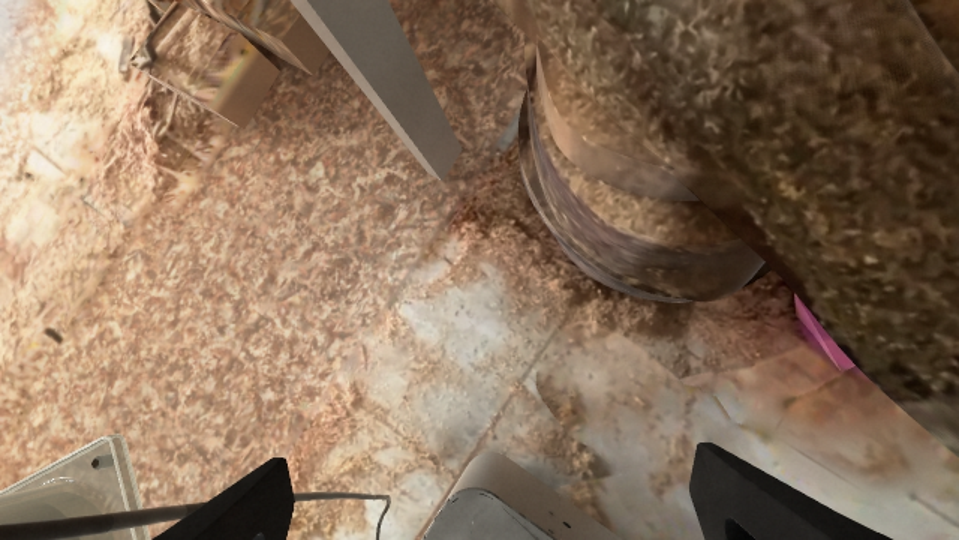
(1) What's the straight-line gap from fingertip to the point at (887,86) (centimetres)? Number only.
Solution: 32.1
(2) Report the horizontal and vertical correction that brings the gripper in line with the point at (702,137). [centimetres]
Solution: right: 15.9 / up: 4.2
(3) Tell me whether the hand should shift up or down, as the wrist camera sees it, to point at the point at (919,158).
Solution: up
(4) Is the target, the point at (919,158), left or right of where the fingers are?
Solution: right
(5) Please estimate how far the point at (919,158) lies ahead of the gripper tips along its pointing axis. [centimetres] Number only.
Solution: 19.5
